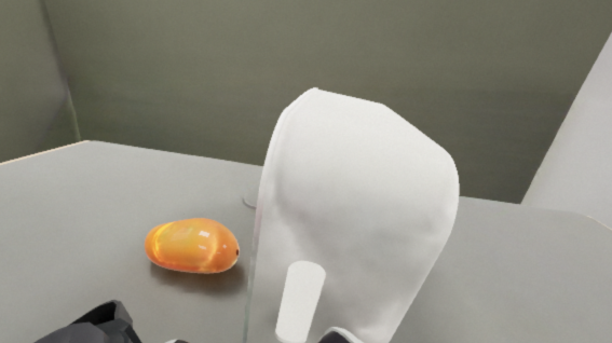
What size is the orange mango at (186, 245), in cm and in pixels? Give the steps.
True size ≈ 10.7 cm
Edge pixels: (144, 245), (238, 245)
Size in pixels = 238 − 144 = 94 px
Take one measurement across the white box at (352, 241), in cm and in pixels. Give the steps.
True size ≈ 8.5 cm
Edge pixels: (254, 221), (436, 259)
Size in pixels = √((436 − 254)² + (259 − 221)²) = 186 px
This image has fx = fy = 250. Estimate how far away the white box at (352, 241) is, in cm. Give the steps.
Distance from the camera = focal length × true size / size in pixels = 250 × 8.5 / 186 = 11.4 cm
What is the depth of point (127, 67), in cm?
125.1
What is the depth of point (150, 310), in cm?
24.3
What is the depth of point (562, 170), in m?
1.053
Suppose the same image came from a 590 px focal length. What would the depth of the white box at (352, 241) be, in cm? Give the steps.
Distance from the camera = focal length × true size / size in pixels = 590 × 8.5 / 186 = 27.0 cm
